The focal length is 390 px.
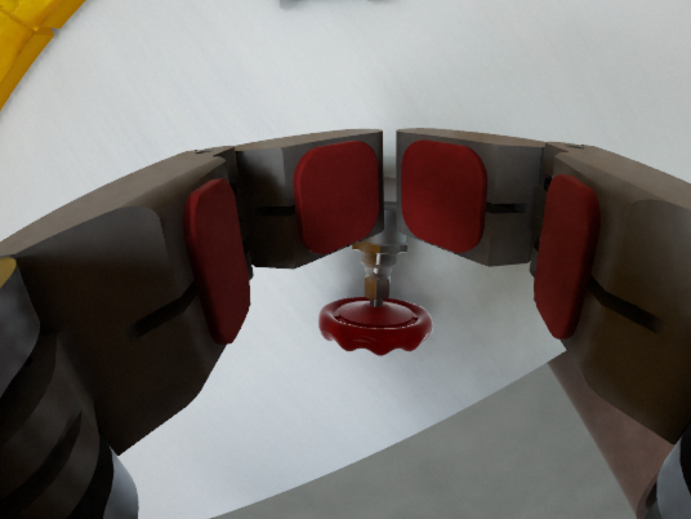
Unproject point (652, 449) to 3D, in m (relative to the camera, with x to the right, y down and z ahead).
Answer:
(0.198, 0.122, 0.171)

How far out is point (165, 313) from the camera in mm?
60

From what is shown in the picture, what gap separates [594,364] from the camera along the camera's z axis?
0.055 meters

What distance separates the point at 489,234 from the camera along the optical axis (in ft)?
0.322

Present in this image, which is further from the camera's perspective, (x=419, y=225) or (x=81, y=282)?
(x=419, y=225)

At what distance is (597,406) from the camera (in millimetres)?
248

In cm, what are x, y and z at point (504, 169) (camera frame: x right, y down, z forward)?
(4.0, -2.4, 9.1)

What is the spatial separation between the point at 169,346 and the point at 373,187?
0.079 metres

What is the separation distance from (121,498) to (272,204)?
7.8 cm

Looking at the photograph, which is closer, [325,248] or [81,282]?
[81,282]

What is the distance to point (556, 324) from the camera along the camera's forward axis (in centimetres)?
6.6

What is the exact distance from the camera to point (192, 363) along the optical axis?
6.3cm

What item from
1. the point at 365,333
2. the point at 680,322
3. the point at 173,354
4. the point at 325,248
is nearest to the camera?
the point at 680,322

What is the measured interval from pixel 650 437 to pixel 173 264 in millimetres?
282

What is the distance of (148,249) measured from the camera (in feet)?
0.175

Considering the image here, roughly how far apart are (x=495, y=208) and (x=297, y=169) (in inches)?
2.14

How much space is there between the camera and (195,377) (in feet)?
0.210

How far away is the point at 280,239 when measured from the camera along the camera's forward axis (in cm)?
10.6

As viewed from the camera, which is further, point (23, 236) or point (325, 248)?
point (325, 248)

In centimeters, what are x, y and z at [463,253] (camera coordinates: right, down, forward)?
(3.4, -0.2, 10.8)

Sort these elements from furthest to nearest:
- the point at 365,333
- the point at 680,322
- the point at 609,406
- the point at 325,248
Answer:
1. the point at 609,406
2. the point at 365,333
3. the point at 325,248
4. the point at 680,322

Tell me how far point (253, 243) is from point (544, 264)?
3.03 inches

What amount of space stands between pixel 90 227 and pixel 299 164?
6.1 cm
